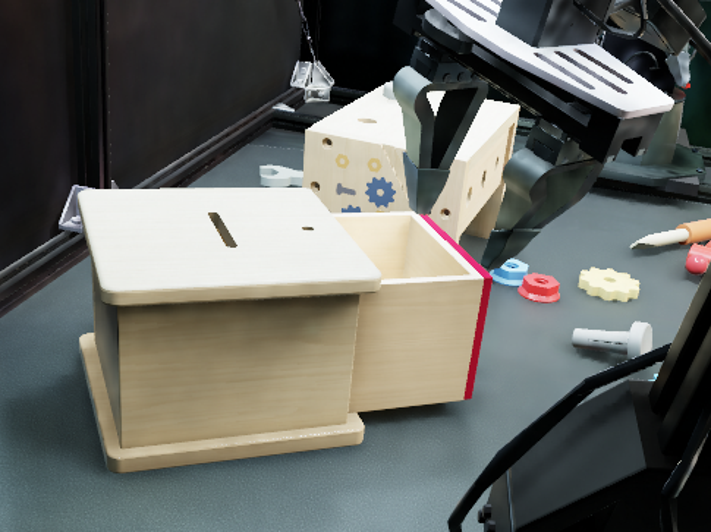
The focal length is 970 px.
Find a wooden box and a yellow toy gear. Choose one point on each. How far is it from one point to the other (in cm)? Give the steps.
Wooden box: at (289, 367), depth ≈ 55.2 cm
Yellow toy gear: at (616, 286), depth ≈ 83.8 cm
Gap across the image ≈ 25.7 cm
Depth gap = 83.8 − 55.2 = 28.6 cm
Distance = √(gap across the image² + depth gap²) = √(25.7² + 28.6²) = 38.5 cm
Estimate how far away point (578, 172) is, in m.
0.484
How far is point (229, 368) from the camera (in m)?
0.538
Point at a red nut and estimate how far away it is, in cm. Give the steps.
Pixel: (549, 286)
Edges: (522, 284), (558, 292)
Span in the image = √((558 − 522)² + (292 − 284)²) = 37 px
True span ≈ 3.1 cm
Depth = focal length × true span ÷ span in the image = 970 × 3.1 ÷ 37 = 81.3 cm
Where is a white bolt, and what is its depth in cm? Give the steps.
Pixel: (642, 336)
Edges: (573, 347), (652, 339)
Span in the image = √((652 − 573)² + (347 − 339)²) = 79 px
True span ≈ 5.8 cm
Depth = focal length × true span ÷ span in the image = 970 × 5.8 ÷ 79 = 71.2 cm
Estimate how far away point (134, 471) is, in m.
0.537
